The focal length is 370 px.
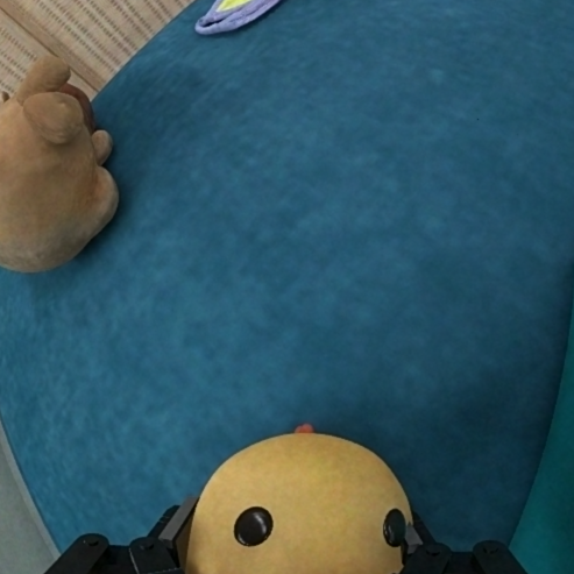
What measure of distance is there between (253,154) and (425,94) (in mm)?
123

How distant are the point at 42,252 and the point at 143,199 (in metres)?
0.09

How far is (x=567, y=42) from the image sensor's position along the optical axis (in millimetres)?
172

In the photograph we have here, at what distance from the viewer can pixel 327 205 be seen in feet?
0.69

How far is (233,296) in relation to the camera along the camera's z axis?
8.61 inches

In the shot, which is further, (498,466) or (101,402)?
(101,402)

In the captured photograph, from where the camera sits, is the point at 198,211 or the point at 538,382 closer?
the point at 538,382

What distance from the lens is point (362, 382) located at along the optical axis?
0.590 feet

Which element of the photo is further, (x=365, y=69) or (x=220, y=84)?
(x=220, y=84)

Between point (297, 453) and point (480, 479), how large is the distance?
97 mm

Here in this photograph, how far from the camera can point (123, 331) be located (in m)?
0.24

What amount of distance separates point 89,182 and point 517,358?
297mm

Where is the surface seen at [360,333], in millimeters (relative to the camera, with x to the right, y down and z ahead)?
(37, 24, 186)

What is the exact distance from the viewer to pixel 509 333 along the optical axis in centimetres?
15.8

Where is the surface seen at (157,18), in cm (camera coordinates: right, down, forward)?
(-34.7, -68.5, 74.0)

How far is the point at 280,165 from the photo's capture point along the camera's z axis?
0.23m

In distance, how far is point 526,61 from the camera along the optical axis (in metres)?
0.18
